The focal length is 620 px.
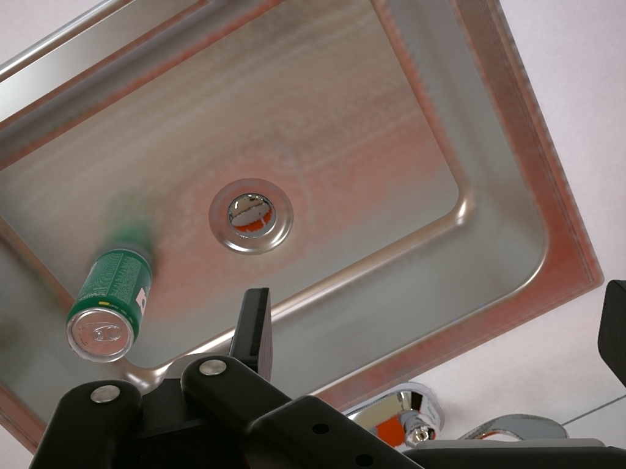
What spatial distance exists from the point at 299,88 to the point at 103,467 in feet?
1.47

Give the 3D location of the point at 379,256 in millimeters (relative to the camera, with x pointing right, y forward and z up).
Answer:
(63, 584, -21)

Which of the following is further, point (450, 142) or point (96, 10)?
point (450, 142)

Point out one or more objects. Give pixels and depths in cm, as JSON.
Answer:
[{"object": "green can", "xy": [110, 333], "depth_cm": 47.9}]

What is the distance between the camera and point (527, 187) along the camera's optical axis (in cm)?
45.2

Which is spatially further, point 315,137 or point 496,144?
point 315,137

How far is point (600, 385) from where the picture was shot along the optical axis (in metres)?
0.54

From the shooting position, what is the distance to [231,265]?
1.894 feet

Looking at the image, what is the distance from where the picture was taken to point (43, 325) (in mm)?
549

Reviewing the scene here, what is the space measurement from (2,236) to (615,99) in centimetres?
50.2

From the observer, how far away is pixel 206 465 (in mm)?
112

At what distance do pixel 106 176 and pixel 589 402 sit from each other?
468 mm

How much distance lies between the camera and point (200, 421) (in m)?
0.11

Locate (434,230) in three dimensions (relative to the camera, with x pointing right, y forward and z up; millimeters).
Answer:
(113, 576, 4)

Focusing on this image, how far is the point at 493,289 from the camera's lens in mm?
502

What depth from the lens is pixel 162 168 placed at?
530mm

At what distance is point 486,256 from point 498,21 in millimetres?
209

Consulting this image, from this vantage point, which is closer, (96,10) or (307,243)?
(96,10)
